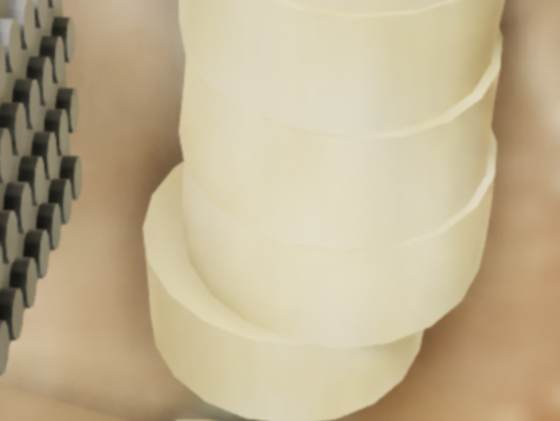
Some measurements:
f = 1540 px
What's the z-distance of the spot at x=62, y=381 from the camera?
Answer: Around 165 mm.
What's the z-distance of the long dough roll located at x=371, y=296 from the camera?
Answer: Around 120 mm.
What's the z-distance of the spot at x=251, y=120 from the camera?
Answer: Around 111 mm.
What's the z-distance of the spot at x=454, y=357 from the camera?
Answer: Around 163 mm.
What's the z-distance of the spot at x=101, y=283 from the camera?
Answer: Around 154 mm.
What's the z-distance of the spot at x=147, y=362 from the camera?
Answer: Around 163 mm.
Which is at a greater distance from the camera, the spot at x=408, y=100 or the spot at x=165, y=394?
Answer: The spot at x=165, y=394, it's more distant.
